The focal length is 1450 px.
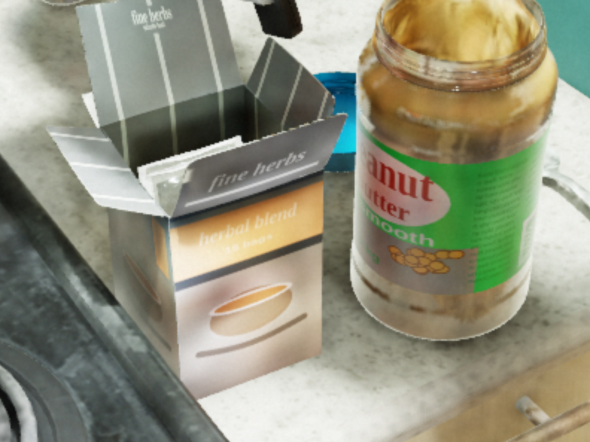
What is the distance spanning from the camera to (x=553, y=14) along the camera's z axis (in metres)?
0.989

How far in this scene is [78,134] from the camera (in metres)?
0.730

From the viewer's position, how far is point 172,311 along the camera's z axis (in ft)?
2.412

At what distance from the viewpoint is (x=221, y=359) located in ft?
2.510

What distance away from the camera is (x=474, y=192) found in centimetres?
74.3

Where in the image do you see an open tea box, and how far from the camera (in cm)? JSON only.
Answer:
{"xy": [173, 273], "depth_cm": 71.3}

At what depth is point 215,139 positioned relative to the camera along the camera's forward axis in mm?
791

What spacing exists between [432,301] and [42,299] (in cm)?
21.0

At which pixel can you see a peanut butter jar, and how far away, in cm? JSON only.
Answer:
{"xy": [471, 67], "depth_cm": 70.5}

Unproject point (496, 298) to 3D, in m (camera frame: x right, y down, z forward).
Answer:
(0.109, 0.042, 0.799)

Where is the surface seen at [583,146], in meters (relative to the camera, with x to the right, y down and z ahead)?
(0.186, -0.049, 0.951)

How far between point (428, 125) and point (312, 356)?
0.157 m

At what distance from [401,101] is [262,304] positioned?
12.8cm

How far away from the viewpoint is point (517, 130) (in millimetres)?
726

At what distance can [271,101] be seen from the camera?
0.757 m
